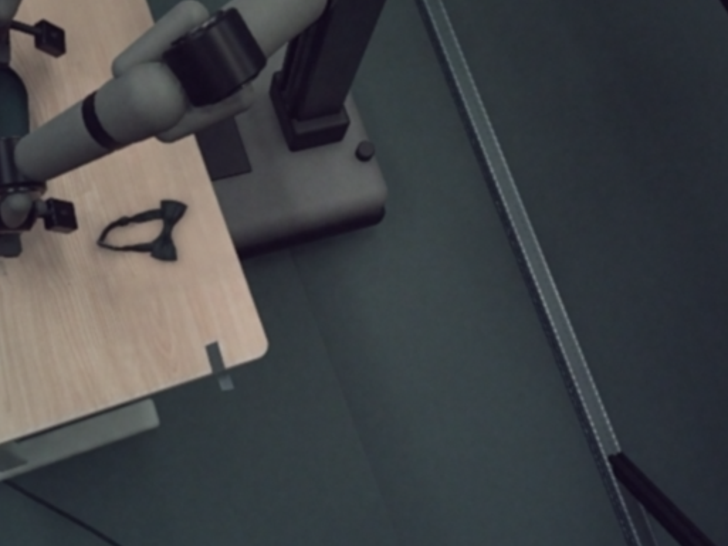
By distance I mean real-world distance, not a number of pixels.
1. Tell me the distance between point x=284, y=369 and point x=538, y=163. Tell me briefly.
approx 0.87 metres
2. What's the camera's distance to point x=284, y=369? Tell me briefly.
Point x=284, y=369 sits about 1.79 metres away.
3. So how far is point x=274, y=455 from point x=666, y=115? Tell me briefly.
Just about 1.42 metres.
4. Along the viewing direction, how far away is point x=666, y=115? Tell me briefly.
2.25 metres from the camera.
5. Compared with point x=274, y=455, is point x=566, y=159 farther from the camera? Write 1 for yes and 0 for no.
1
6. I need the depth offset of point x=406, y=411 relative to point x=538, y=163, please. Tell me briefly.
-0.28 metres.
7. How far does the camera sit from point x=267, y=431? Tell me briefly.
Close to 1.74 metres.
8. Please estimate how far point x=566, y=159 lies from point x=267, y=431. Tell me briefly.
Roughly 1.06 metres.
